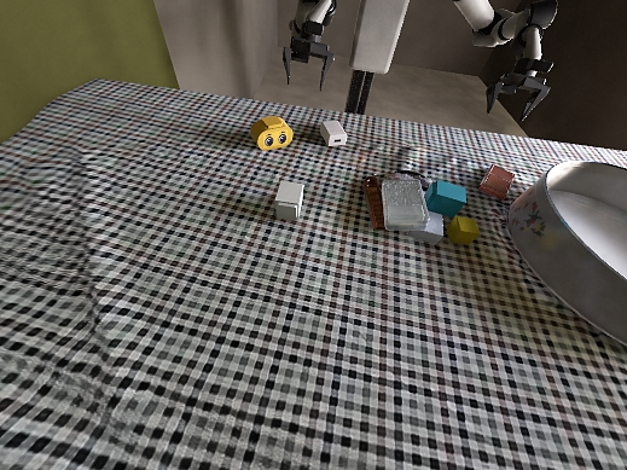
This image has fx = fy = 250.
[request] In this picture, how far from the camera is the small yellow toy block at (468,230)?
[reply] 32.5 centimeters, roughly.
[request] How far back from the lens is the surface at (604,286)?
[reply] Its depth is about 26.3 centimeters.
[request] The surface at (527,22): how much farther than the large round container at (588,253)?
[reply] Estimated 39.0 centimeters.
